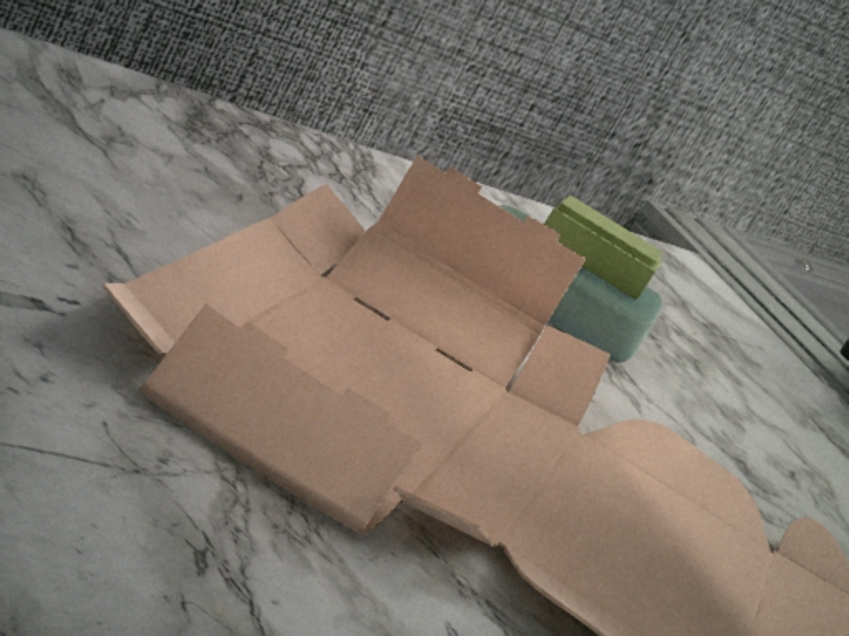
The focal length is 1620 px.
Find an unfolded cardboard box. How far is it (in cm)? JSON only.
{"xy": [657, 540], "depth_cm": 66.9}
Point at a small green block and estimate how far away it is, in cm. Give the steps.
Location: (589, 236)
Edge pixels: (549, 213), (651, 277)
Size in the image = √((651 − 549)² + (277 − 213)²) = 120 px
True size ≈ 6.3 cm
Depth = focal length × true size ÷ size in the image = 1620 × 6.3 ÷ 120 = 85.0 cm
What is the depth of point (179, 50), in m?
0.969
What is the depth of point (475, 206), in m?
0.770
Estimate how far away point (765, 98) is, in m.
1.161
